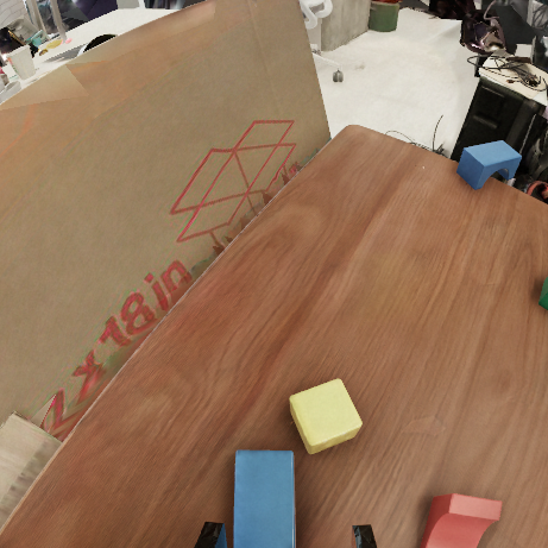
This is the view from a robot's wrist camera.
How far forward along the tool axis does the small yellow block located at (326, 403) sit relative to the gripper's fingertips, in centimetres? Approximately 5.8 cm.
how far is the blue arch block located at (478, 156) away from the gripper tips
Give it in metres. Approximately 0.327 m.
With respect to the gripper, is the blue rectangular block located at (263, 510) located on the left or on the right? Left.
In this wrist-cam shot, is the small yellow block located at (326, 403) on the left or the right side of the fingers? Right.
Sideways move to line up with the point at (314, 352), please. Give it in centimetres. Right by 1.2 cm.
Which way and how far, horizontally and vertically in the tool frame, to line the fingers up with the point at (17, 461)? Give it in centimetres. Left by 18.2 cm, then down by 1.6 cm.
